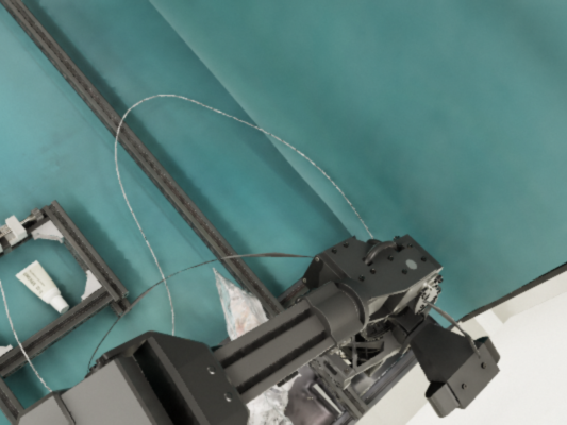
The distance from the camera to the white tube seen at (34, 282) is 86.4 centimeters.
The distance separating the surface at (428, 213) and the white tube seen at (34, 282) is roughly 50.0 centimeters.
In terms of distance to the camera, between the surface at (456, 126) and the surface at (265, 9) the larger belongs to the surface at (265, 9).
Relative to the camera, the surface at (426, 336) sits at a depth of 66.4 centimeters.
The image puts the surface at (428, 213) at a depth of 88.4 centimeters.
